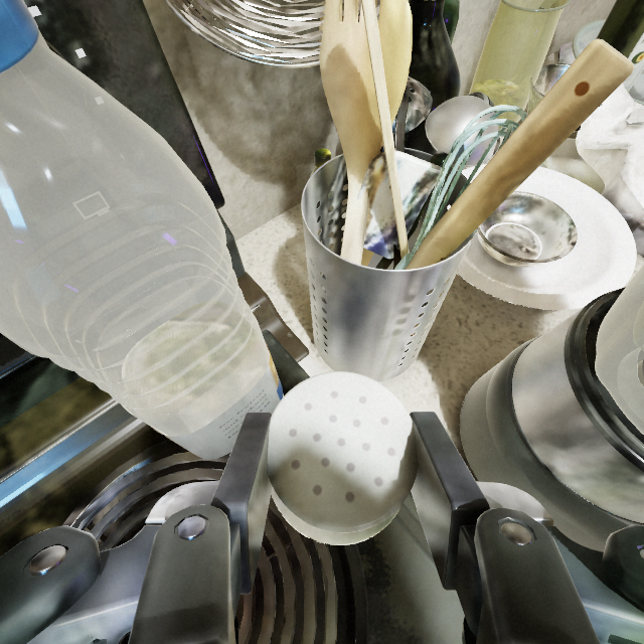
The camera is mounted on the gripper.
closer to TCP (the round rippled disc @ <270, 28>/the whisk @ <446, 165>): The whisk
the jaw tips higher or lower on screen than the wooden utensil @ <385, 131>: Lower
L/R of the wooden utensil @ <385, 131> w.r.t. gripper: Right
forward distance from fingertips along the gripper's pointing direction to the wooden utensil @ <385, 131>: 141 mm
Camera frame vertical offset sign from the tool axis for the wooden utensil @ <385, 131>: Up
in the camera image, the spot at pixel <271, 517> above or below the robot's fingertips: Below
